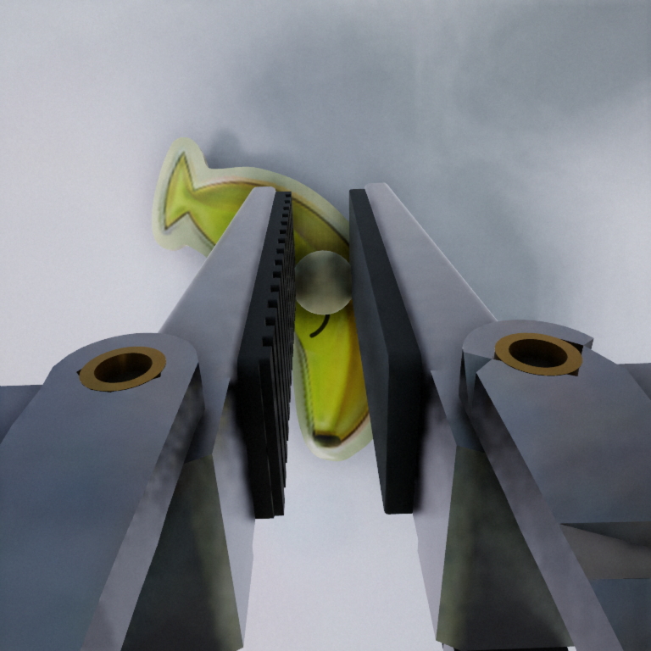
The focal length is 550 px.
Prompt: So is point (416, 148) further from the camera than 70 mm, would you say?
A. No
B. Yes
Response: B. Yes

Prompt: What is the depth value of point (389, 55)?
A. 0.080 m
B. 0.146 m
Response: B. 0.146 m

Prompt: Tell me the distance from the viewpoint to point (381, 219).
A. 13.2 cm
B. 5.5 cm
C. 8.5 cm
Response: C. 8.5 cm

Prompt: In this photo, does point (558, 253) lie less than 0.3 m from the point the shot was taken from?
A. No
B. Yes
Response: B. Yes

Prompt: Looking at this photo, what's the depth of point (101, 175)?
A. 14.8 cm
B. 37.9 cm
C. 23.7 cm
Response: A. 14.8 cm

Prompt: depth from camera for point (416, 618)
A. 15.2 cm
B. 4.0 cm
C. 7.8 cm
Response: A. 15.2 cm

